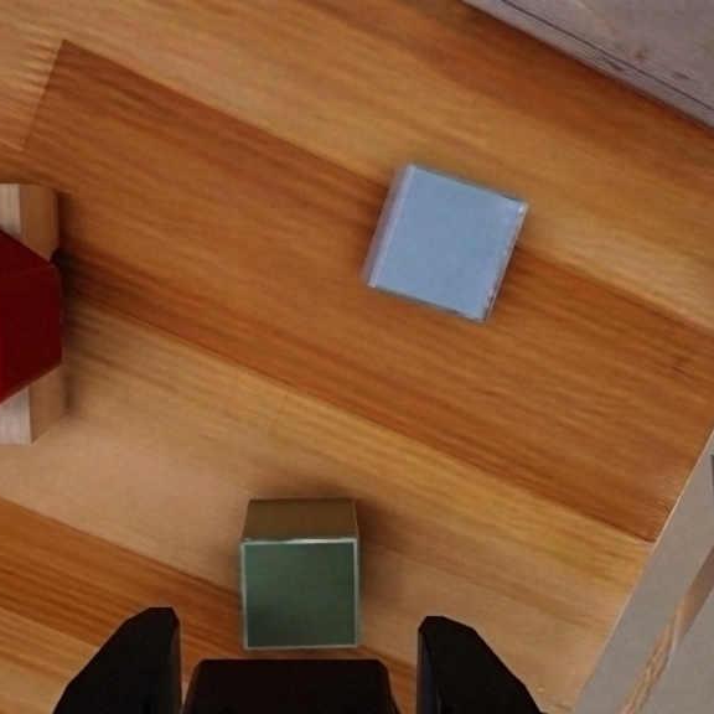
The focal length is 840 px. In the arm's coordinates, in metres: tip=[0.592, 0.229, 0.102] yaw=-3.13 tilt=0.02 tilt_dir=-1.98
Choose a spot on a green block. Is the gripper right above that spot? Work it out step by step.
Green block: pixel (278, 544)
Where the gripper would land: (301, 618)
Gap right in the image ≈ -0.006 m
Gap up in the image ≈ 0.019 m
Image right, in the arm's axes = (cos(yaw), sin(yaw)) = (cos(-3.13), sin(-3.13)) = (-1.000, -0.012)
Image up, in the arm's axes = (-sin(yaw), cos(yaw)) = (0.012, -1.000)
Move = gap right × image right + gap up × image up = -0.006 × (-1.000, -0.012) + 0.019 × (0.012, -1.000) = (0.006, -0.019) m
Target = tip + move = (0.592, 0.229) + (0.006, -0.019) = (0.598, 0.210) m
Distance to move = √(0.006² + (-0.019)²) = 0.01992 m
Lined up (within 0.02 m)? 0.01992 < 0.02, so yes
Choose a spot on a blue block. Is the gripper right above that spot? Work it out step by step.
Blue block: pixel (445, 217)
Where the gripper would land: (301, 618)
Gap right in the image ≈ 0.033 m
Gap up in the image ≈ 0.098 m
Image right, in the arm's axes = (cos(yaw), sin(yaw)) = (cos(-3.13), sin(-3.13)) = (-1.000, -0.012)
Image up, in the arm's axes = (-sin(yaw), cos(yaw)) = (0.012, -1.000)
Move = gap right × image right + gap up × image up = 0.033 × (-1.000, -0.012) + 0.098 × (0.012, -1.000) = (-0.032, -0.098) m
Target = tip + move = (0.592, 0.229) + (-0.032, -0.098) = (0.560, 0.131) m
Distance to move = √((-0.032)² + (-0.098)²) = 0.103 m
Lined up (within 0.02 m)? 0.103 ≥ 0.02, so no
